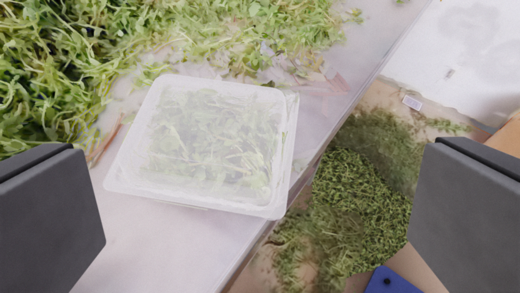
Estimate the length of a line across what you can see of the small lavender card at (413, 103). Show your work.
Actual span ≈ 8.6 cm
Opposite edges: (403, 98), (420, 107)
Span in pixels = √((420 − 403)² + (107 − 98)²) = 19 px
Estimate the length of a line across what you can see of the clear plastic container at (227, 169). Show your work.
Actual span ≈ 12.0 cm
Opposite edges: (129, 128), (292, 156)
Span in pixels = √((292 − 129)² + (156 − 128)²) = 165 px
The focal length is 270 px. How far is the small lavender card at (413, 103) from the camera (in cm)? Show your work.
Depth = focal length × actual span / span in pixels = 270 × 8.6 / 19 = 122.2 cm
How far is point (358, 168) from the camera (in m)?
1.04
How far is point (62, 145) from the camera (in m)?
0.06
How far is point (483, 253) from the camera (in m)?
0.05
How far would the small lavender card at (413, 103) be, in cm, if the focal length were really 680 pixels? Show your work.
Depth = focal length × actual span / span in pixels = 680 × 8.6 / 19 = 307.8 cm
